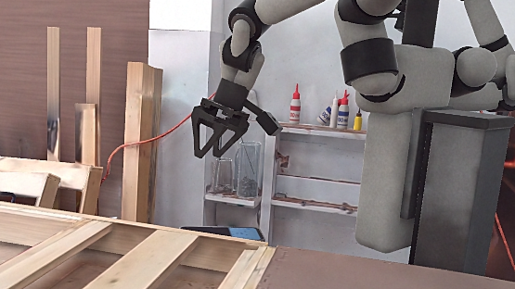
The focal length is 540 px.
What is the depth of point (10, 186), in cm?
205.3
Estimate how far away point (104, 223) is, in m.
0.961
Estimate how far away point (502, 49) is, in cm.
130.6
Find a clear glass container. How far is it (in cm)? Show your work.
Location: (247, 165)
Edges: (247, 198), (250, 140)
Size in pixels = sqrt((250 - 247)^2 + (198 - 140)^2) = 58 px
Real size ≈ 22.1 cm
Distance = focal length * real size / size in pixels = 540 * 22.1 / 58 = 205.8 cm
